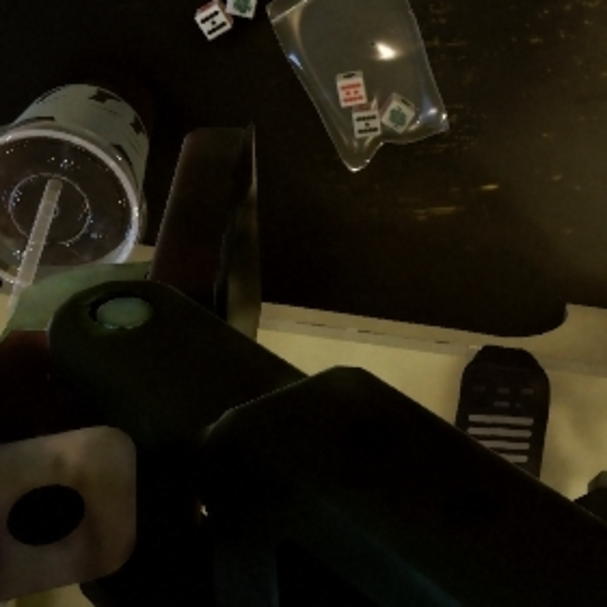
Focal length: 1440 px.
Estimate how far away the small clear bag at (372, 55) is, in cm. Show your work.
Physical size ≈ 7.4 cm
Edge pixels: (304, 87), (421, 34)
Size in the image = √((421 − 304)² + (87 − 34)²) = 128 px
Depth = focal length × physical size / size in the image = 1440 × 7.4 / 128 = 83.2 cm
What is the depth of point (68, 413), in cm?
11.0
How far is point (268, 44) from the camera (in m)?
0.839
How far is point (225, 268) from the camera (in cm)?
12.5
